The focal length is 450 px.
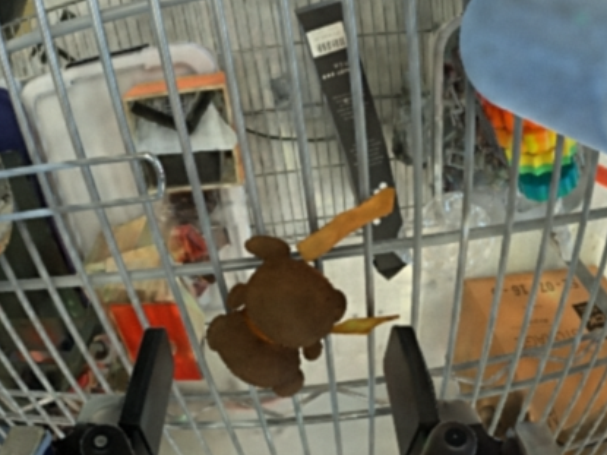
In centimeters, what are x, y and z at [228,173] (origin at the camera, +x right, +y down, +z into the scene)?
(-9.7, -7.0, 57.1)

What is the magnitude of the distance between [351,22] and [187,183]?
45.8 cm

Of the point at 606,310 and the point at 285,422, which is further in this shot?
the point at 606,310

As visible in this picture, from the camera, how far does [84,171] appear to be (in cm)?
14.8

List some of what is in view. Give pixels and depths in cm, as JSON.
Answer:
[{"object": "brown plush toy", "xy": [284, 306], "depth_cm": 15.3}]

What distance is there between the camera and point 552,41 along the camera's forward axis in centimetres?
8.5

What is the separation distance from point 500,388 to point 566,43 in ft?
0.671

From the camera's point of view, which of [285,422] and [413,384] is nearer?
[413,384]

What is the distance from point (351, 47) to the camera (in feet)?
0.429

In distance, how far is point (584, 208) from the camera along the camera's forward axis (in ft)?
0.547

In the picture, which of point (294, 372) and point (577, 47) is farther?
point (294, 372)

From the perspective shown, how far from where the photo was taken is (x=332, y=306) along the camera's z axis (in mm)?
162

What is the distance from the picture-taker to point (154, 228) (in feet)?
0.530

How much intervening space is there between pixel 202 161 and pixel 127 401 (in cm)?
46.1

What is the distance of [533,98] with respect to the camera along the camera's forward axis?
10.0cm

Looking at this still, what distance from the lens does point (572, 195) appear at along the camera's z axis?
726mm

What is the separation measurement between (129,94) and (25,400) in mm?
640

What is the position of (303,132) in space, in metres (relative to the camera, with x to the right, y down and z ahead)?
(0.000, -0.031, 0.145)
